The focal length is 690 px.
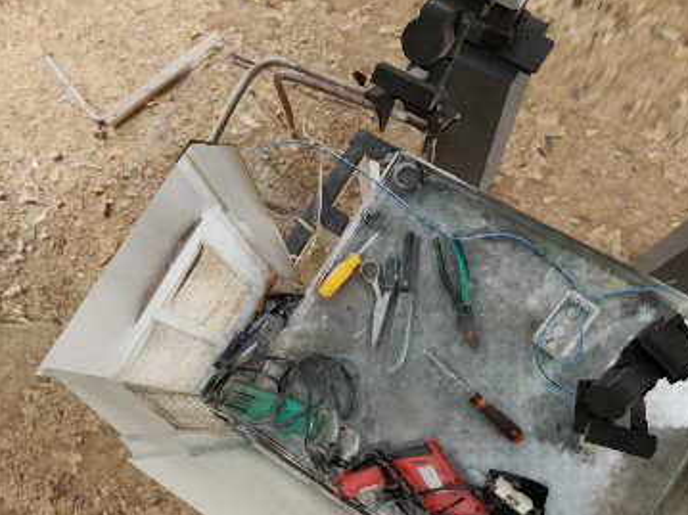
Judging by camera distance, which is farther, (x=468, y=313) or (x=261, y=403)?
(x=468, y=313)

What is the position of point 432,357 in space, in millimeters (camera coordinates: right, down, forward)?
(158, 181, 1251)

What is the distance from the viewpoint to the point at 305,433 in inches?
45.80

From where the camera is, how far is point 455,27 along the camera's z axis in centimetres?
95.1

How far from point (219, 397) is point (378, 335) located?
1.030 feet

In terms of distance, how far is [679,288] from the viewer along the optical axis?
1.782m

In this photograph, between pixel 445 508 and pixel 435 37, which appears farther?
pixel 445 508

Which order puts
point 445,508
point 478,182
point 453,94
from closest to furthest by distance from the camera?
point 445,508, point 453,94, point 478,182

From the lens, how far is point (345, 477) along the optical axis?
3.869 feet

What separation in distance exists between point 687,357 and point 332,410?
1.761ft

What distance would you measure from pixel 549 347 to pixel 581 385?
9.5 centimetres

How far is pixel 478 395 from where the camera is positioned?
1.219m

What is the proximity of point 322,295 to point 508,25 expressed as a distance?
565 mm

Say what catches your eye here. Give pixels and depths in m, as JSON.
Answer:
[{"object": "green angle grinder", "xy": [271, 403], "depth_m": 1.181}, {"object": "green handled pliers", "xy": [466, 328], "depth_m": 1.261}, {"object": "red drill", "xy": [418, 470], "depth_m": 1.165}]

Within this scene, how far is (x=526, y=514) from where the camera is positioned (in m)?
1.178

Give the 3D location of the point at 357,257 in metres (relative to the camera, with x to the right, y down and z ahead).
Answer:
(0.024, 0.002, 1.301)

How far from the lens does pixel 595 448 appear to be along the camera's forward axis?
46.59 inches

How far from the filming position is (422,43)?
92.9 centimetres
